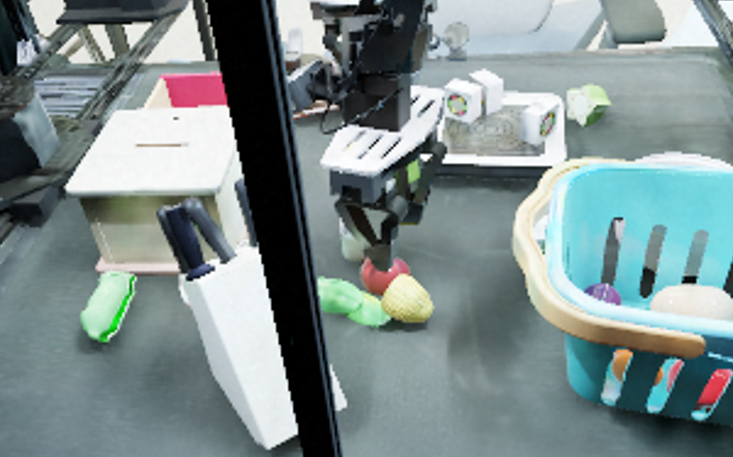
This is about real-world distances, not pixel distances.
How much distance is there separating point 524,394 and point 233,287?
248 mm

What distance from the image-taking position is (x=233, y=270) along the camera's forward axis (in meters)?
0.502

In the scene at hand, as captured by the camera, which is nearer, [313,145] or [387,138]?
[387,138]

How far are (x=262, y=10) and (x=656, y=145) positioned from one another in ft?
2.280

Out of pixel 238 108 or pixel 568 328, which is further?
pixel 568 328

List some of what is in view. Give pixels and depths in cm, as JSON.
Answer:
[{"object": "white block", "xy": [541, 111], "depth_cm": 77.0}, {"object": "toy kitchen knife", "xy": [221, 252], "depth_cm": 50.9}, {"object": "green elongated toy", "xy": [94, 318], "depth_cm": 62.0}]

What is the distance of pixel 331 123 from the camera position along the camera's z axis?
36.54 inches

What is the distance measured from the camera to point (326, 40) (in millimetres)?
816

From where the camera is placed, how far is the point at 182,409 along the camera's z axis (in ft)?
1.882

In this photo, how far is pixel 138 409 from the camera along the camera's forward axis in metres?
0.576

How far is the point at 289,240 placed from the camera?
306 millimetres

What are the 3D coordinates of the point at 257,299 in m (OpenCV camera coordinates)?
(-0.079, 0.052, 0.510)

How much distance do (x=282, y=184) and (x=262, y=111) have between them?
0.033 meters

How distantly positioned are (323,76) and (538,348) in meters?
0.287

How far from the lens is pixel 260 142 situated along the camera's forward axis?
28.3 centimetres

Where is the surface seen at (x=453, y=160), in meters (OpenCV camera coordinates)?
(0.092, -0.073, 0.778)

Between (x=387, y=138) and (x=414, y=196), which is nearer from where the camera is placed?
(x=387, y=138)

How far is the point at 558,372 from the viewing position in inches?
22.98
